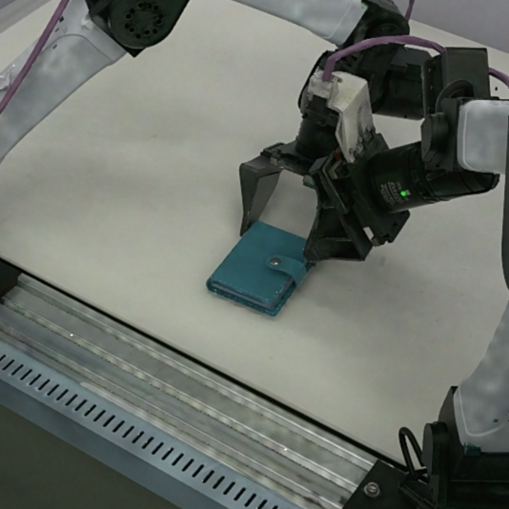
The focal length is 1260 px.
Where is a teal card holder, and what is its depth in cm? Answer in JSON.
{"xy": [253, 266], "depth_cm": 129.6}
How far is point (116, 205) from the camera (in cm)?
140.2
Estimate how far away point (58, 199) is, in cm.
140.7
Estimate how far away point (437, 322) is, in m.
1.274
